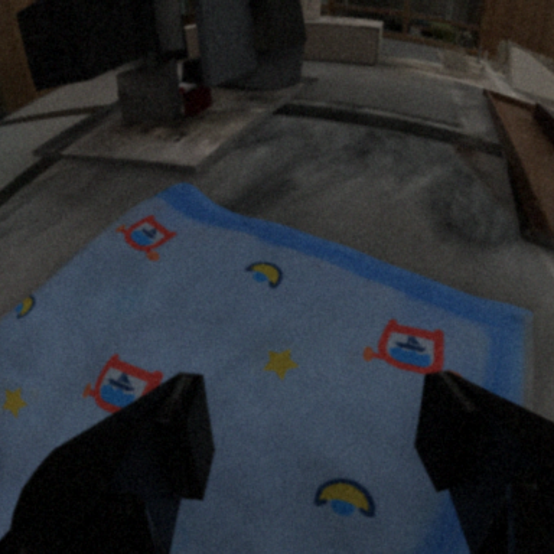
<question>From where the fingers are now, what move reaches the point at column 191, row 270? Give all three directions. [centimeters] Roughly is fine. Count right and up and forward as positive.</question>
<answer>-6, 2, 10</answer>
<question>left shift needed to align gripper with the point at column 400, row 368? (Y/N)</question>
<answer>N</answer>
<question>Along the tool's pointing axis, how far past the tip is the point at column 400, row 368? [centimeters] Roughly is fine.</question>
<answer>5</answer>
